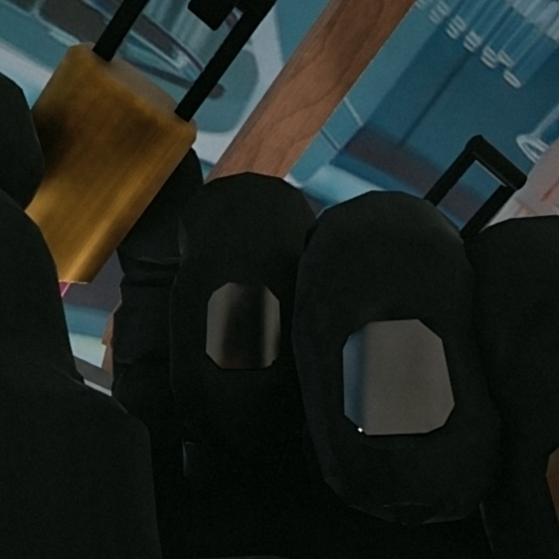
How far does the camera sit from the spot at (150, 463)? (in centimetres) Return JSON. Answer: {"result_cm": 4.7}
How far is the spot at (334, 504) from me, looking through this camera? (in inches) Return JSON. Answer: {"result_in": 2.9}
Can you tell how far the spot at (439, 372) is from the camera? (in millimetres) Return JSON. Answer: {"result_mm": 42}
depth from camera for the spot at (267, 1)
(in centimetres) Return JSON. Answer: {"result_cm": 9.1}
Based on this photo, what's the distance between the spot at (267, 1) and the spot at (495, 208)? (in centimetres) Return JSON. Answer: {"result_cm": 9.2}
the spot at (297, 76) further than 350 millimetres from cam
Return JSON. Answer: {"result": false}
